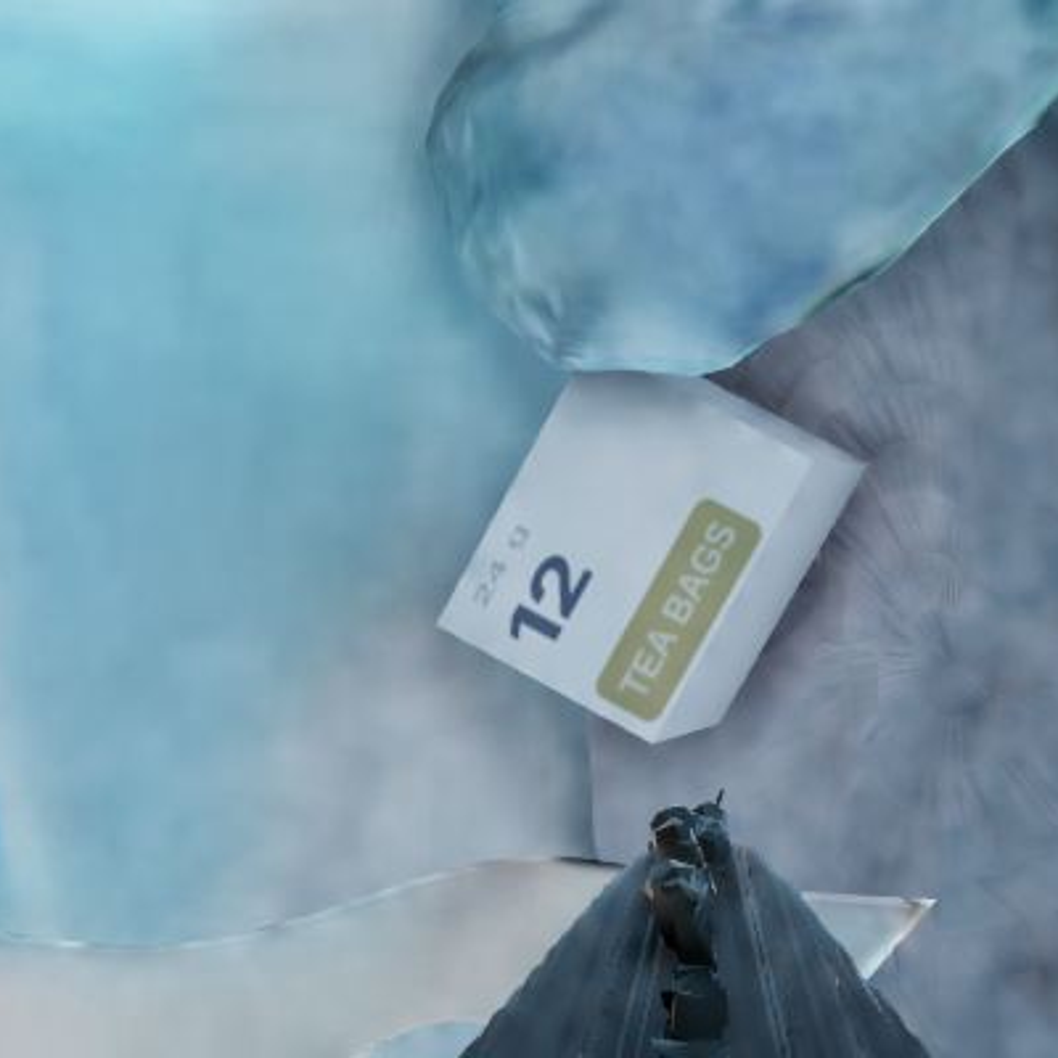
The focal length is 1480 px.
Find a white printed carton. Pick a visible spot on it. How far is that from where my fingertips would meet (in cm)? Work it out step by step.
Where the fingertips would meet: pixel (698, 940), depth ~ 7.8 cm
White printed carton: pixel (728, 501), depth ~ 23.6 cm
Forward = object depth - fingertip depth = 23.6 - 7.8 = 15.8 cm
Right of the fingertips ~ 0.4 cm
Down from the fingertips ~ -2.6 cm
Distance = sqrt(forward**2 + right**2 + down**2) = sqrt(15.8**2 + 0.4**2 + (-2.6)**2) = 16.0 cm
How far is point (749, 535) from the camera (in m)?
0.23
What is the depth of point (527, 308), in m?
0.23
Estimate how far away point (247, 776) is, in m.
0.23
